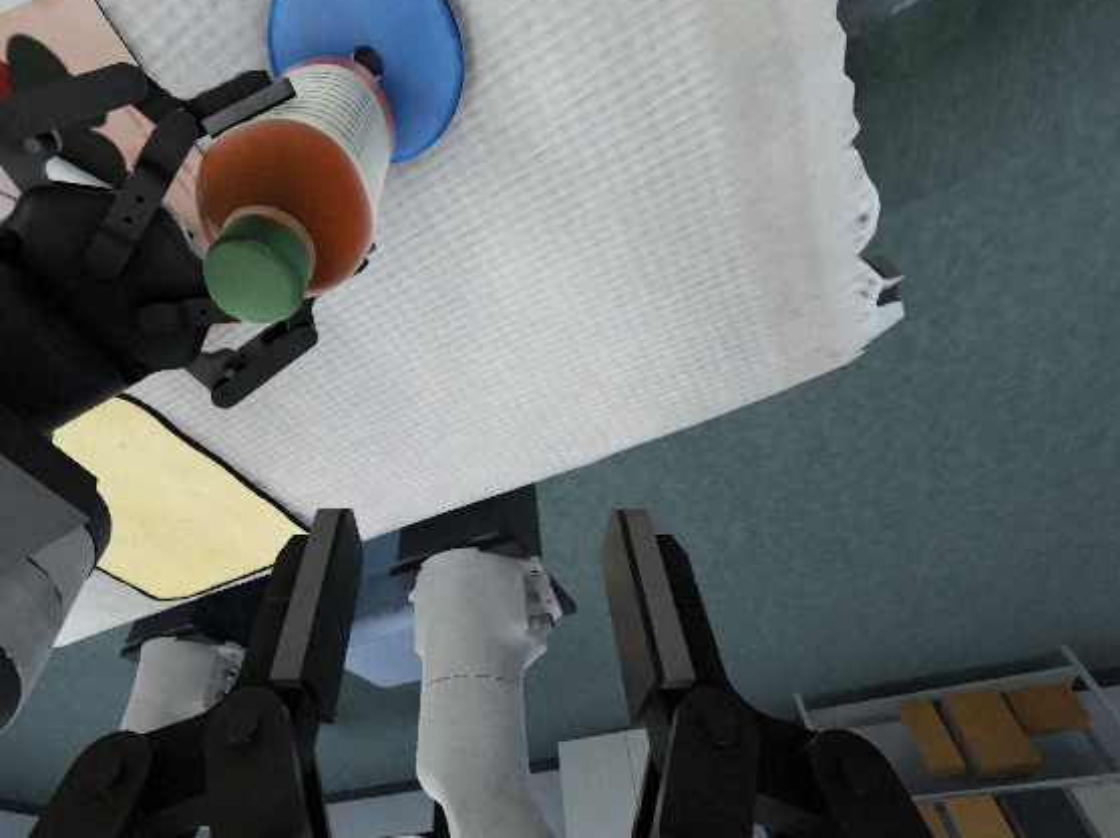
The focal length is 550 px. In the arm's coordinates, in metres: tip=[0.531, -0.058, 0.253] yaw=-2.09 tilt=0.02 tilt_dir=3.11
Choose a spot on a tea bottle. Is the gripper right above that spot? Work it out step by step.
Tea bottle: at (328, 145)
Going straight down, the gripper lands at: (478, 123)
Gap right in the picture ≈ -0.054 m
Gap up in the picture ≈ 0.037 m (as if seen from straight overhead; perspective puts the point's pixel below the landing spot)
Picture right, in the arm's axes = (cos(yaw), sin(yaw)) = (cos(-2.09), sin(-2.09)) = (-0.496, -0.868)
Picture up, in the arm's axes = (-sin(yaw), cos(yaw)) = (0.868, -0.496)
Move = gap right · picture right + gap up · picture up = -0.054 · (-0.496, -0.868) + 0.037 · (0.868, -0.496) = (0.059, 0.029) m
New position = tip + move = (0.531, -0.058) + (0.059, 0.029) = (0.590, -0.029) m
Length of the move = √(0.059² + 0.029²) = 0.066 m
Lined up (within 0.02 m)? 0.066 ≥ 0.02, so no
